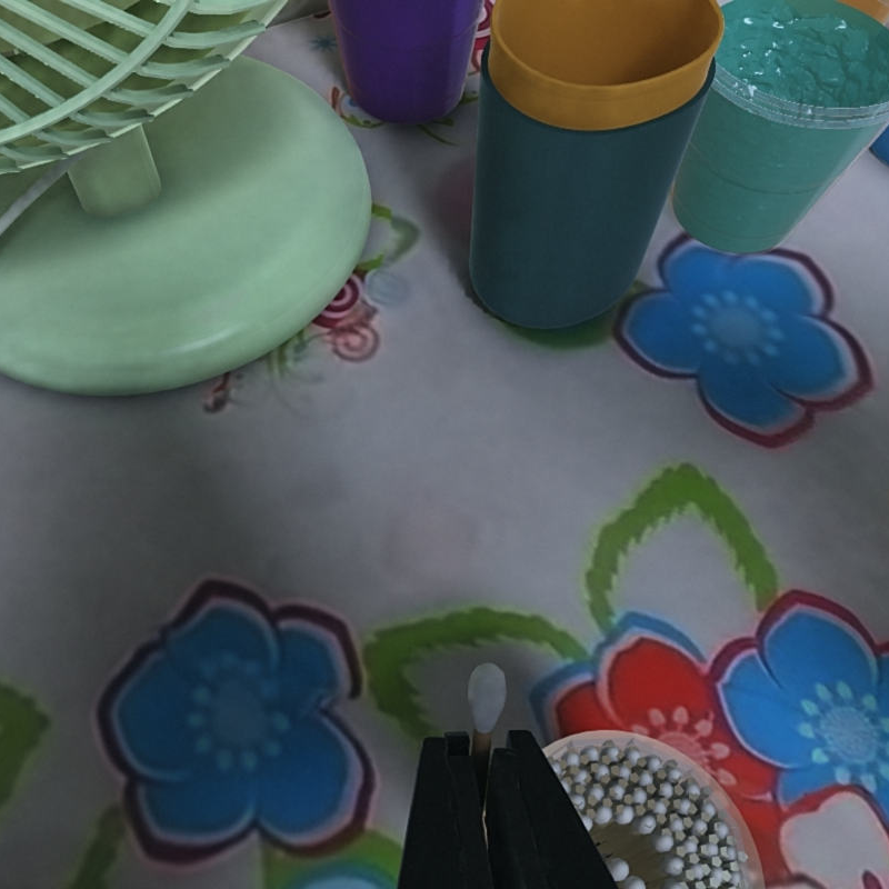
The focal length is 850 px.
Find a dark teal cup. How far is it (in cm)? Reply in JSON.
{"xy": [612, 107], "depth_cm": 23.0}
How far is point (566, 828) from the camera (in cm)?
8.3
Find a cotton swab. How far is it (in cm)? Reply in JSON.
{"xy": [491, 686], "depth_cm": 8.9}
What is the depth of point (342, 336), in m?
0.32
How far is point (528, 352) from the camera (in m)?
0.32
